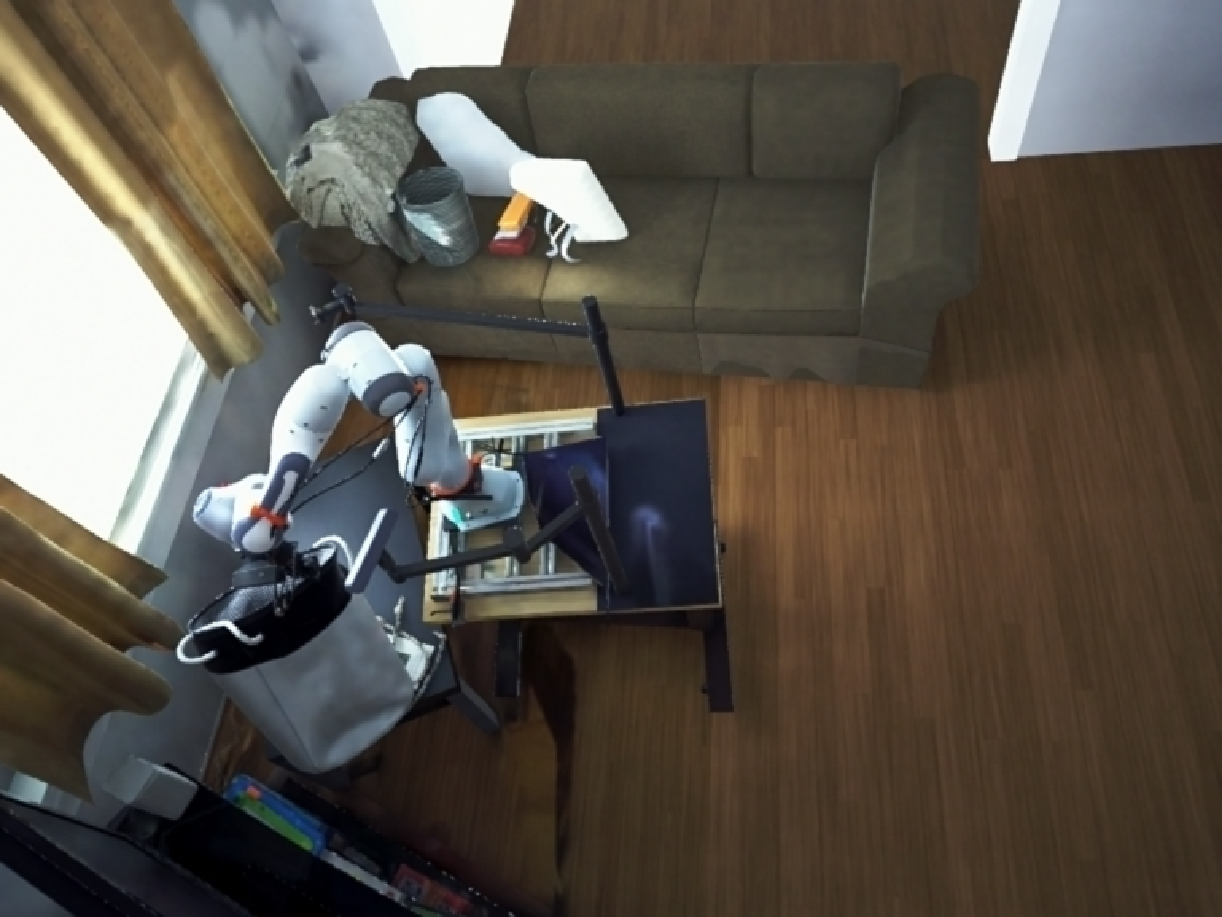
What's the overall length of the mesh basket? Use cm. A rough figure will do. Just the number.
35
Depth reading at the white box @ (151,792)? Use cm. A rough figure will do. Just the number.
221
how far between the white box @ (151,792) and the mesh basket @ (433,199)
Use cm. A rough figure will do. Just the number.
212
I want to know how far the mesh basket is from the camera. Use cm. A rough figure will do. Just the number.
331
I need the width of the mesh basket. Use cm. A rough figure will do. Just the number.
22
